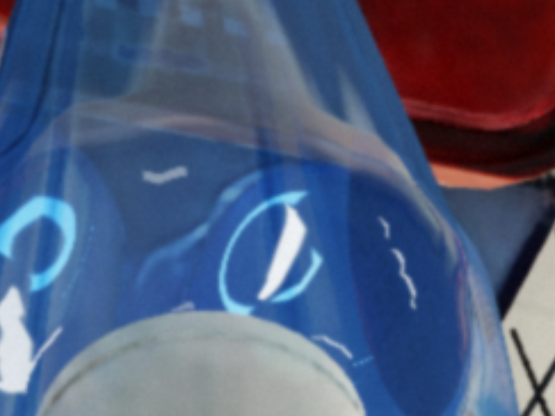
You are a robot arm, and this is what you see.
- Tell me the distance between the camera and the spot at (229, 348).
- approximately 10.4 centimeters
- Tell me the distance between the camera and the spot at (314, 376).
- approximately 10.6 centimeters
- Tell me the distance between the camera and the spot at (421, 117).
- approximately 37.5 centimeters
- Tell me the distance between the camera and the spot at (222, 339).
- approximately 10.5 centimeters
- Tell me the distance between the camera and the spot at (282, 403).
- approximately 9.9 centimeters
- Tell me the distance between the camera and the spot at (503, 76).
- approximately 39.6 centimeters
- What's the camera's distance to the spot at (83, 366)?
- approximately 10.7 centimeters
